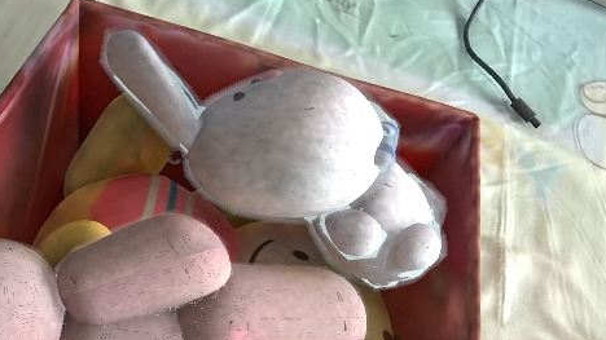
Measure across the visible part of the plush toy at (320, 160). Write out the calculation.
Actual size: about 14.5 cm
Endpoints: (102, 41), (442, 227)
Apparent size = sqrt((442 - 102)^2 + (227 - 41)^2) = 388 px
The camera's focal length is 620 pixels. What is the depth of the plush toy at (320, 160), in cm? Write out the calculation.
Depth = focal length * actual size / apparent size = 620 * 14.5 / 388 = 23.2 cm
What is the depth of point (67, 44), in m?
0.278
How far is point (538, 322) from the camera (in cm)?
38.4
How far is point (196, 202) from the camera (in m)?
0.273
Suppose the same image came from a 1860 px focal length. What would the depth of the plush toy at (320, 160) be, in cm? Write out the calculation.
Depth = focal length * actual size / apparent size = 1860 * 14.5 / 388 = 69.5 cm
